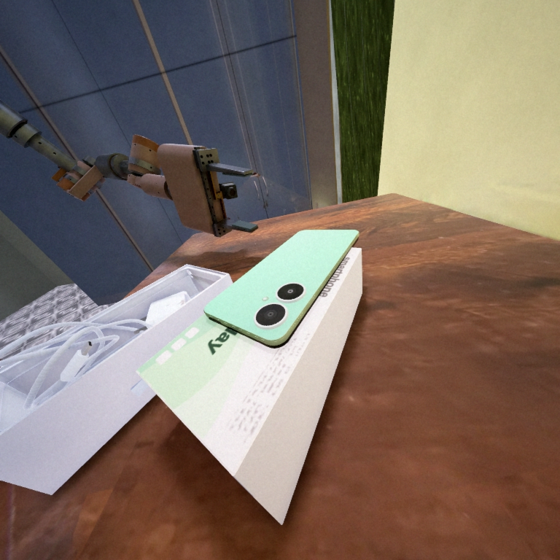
Find the distance between the point at (223, 377) and the camera. Answer in centimetres. Reply in plain English. -> Maybe 9.9 cm.
Report the depth value at the white charging cable at (78, 357). Answer in centimetres. Reply in plain English. -> I'd estimate 11.9 cm.
How far from the camera would you say the mint green smartphone at (306, 265) is? Answer in centimetres. Reply in plain English. -> The mint green smartphone at (306, 265) sits about 16.5 cm away.
Judging by depth only, is the point at (75, 9) nearer to the viewer than the point at (101, 390)? Reply YES or NO. -> NO
